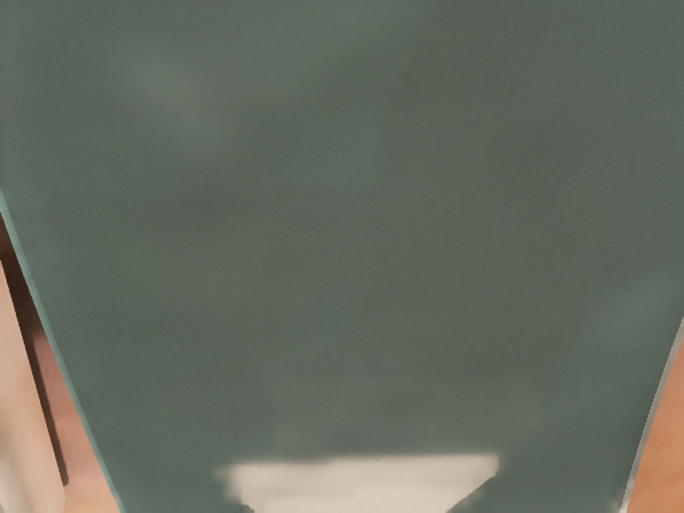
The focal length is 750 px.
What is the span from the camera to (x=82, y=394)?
59mm

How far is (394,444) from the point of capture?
64mm

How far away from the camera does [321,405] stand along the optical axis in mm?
60

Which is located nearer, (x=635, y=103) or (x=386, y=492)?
(x=635, y=103)

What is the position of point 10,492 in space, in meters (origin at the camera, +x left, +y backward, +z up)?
(0.031, -0.070, -0.022)

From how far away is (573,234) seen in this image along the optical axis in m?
0.05

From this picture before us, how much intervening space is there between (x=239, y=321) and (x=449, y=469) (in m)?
0.03

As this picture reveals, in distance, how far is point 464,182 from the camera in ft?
0.15

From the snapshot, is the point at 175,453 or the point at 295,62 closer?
the point at 295,62

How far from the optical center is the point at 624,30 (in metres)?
0.04

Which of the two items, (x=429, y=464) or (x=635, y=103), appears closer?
(x=635, y=103)

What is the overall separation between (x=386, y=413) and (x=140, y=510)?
0.03m

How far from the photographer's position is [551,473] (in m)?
0.07

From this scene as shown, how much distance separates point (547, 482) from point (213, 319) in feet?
0.12

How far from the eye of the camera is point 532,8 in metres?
0.04

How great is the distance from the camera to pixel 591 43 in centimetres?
3.9

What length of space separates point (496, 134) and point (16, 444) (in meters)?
0.05

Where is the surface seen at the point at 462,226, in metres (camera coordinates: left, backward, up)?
(-0.008, -0.048, 0.002)

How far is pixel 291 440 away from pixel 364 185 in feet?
0.09

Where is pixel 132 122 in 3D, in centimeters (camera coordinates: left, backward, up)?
(1.2, -4.3, 0.8)
